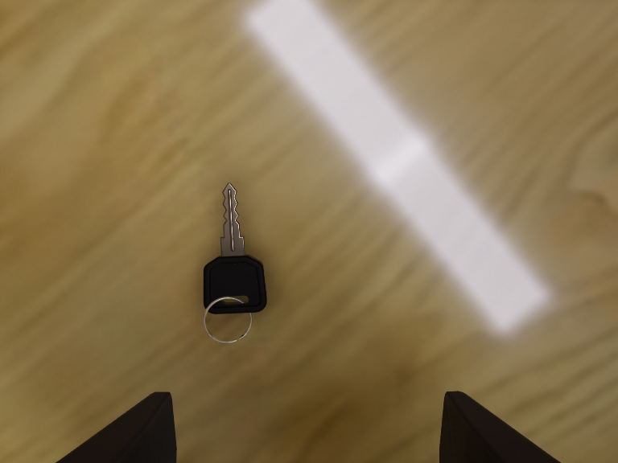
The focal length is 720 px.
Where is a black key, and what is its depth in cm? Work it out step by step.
Position in the image: (224, 279)
Edge pixels: (208, 262), (263, 263)
Size in the image = √((263 - 208)² + (263 - 262)²) = 55 px
True size ≈ 1.8 cm
Depth = focal length · true size / size in the image = 720 · 1.8 / 55 = 23.6 cm
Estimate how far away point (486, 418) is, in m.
0.101
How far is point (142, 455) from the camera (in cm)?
9.7
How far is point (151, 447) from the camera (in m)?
0.102
